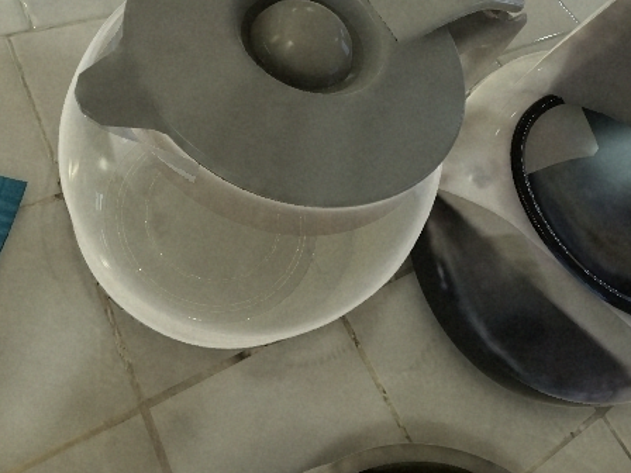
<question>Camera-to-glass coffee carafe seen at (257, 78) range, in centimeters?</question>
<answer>12.0 centimeters</answer>
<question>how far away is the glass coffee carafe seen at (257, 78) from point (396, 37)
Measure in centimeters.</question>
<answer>4.8 centimeters</answer>
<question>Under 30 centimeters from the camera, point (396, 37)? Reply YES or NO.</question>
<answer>YES</answer>
